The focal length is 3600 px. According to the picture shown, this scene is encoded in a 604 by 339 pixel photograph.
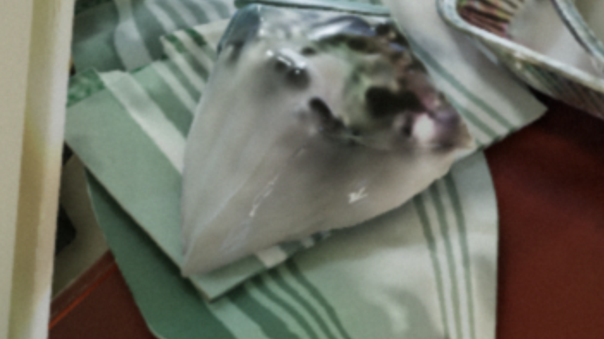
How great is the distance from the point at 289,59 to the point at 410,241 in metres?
0.117

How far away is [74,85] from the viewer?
1953mm

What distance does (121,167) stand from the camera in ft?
6.321

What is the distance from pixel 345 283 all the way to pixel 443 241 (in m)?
0.063

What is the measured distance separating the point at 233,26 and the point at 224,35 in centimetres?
1.4

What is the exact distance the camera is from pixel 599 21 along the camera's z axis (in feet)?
6.641

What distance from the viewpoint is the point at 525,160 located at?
1976mm

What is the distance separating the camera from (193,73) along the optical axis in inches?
77.30

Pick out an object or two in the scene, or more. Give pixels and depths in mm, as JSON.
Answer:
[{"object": "crumpled plastic packet", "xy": [332, 133], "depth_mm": 1902}]

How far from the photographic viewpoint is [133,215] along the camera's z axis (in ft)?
6.267

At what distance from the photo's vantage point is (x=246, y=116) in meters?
1.911

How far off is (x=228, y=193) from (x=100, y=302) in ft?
0.289

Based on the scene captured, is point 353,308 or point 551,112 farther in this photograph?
point 551,112

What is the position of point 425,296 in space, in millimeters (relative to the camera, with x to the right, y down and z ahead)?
(65, 67, 1889)

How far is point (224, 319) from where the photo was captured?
187.5cm

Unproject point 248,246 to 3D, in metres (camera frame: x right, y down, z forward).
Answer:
(-0.028, 0.041, 1.899)
